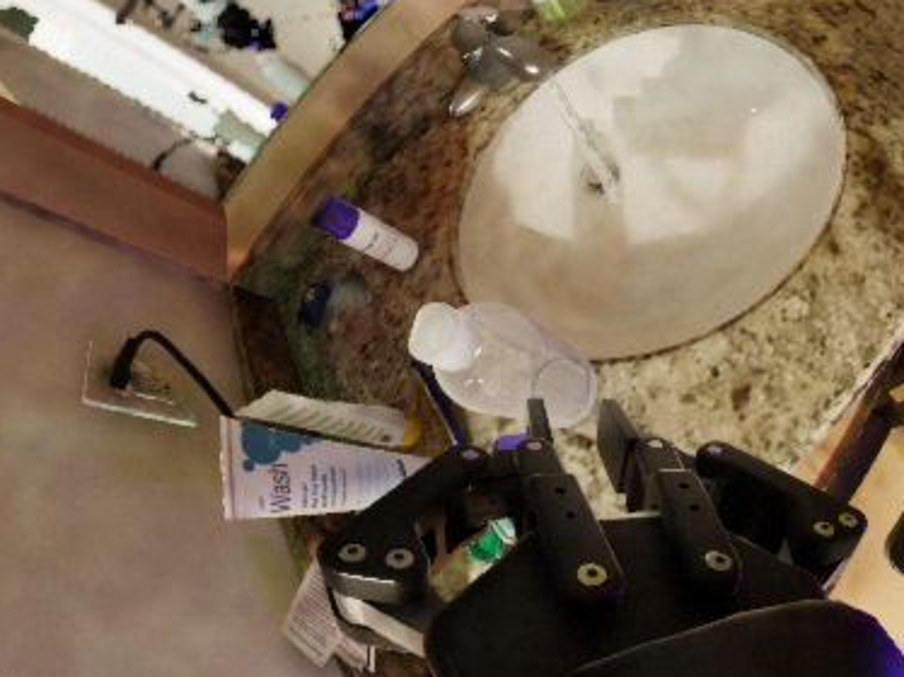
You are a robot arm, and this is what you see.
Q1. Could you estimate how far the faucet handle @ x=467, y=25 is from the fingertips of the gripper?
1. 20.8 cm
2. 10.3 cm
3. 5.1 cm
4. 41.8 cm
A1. 4. 41.8 cm

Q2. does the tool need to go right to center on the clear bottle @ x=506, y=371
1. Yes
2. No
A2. 2. No

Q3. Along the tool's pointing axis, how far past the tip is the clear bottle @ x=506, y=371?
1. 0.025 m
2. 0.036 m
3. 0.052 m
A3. 2. 0.036 m

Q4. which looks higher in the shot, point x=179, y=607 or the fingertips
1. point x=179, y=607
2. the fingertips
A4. 2. the fingertips

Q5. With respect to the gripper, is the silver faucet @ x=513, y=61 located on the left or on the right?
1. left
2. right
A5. 1. left

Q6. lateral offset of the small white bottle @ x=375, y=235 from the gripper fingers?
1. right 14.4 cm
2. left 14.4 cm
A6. 2. left 14.4 cm

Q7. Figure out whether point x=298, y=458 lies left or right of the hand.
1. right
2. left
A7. 2. left

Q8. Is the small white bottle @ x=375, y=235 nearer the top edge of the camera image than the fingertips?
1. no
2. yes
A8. 2. yes

